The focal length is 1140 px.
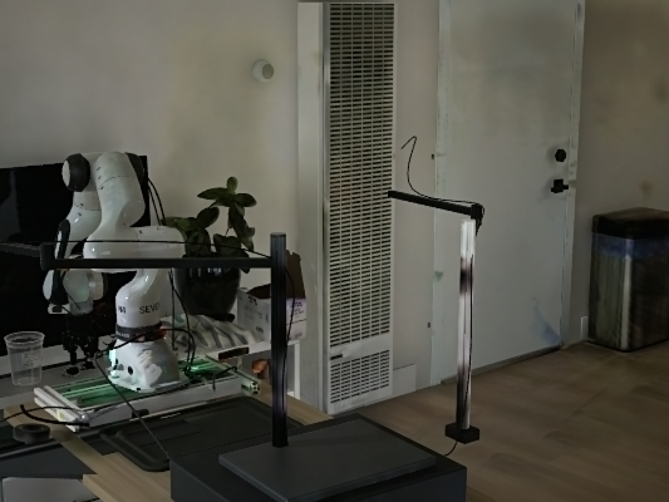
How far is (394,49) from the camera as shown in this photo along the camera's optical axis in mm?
4469

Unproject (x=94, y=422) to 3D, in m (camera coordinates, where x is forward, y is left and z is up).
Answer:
(2.747, 0.577, -0.412)

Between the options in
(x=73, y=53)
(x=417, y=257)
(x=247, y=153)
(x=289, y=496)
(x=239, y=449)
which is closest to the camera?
(x=289, y=496)

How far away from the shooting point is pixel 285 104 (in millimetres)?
4333

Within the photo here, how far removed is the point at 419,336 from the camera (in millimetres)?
5030

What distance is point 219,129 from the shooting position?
4157 mm

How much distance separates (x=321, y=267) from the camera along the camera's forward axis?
14.550 ft

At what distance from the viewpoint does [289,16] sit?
4.274 m

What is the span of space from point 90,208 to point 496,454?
196.8 cm

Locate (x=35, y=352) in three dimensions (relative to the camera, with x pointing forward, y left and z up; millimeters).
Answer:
(3349, 876, -296)

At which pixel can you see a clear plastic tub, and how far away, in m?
(32,353), 3.341 m

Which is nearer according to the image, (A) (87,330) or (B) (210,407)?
(B) (210,407)

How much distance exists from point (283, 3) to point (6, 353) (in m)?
1.651

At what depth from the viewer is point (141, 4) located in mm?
3867

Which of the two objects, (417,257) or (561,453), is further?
(417,257)

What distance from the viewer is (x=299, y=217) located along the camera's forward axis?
446.3cm

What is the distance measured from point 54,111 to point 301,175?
1.056 metres

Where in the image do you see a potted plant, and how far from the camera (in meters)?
[244, 232], 3.871 meters

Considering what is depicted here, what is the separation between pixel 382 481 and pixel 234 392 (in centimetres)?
82.6
